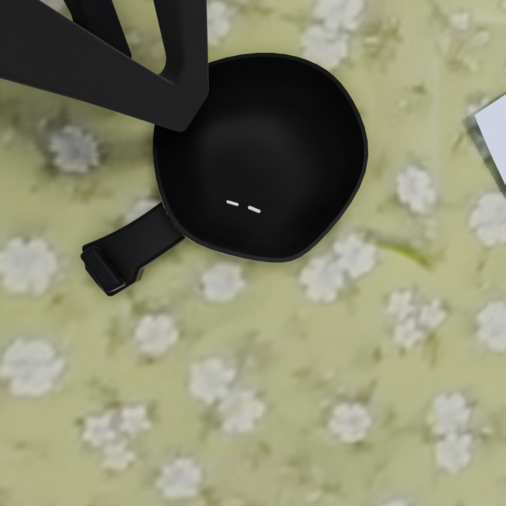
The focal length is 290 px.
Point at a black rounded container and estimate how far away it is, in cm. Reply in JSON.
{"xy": [250, 188], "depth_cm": 11.3}
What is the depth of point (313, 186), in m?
0.112
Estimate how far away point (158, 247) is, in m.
0.104
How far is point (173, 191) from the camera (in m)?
0.101
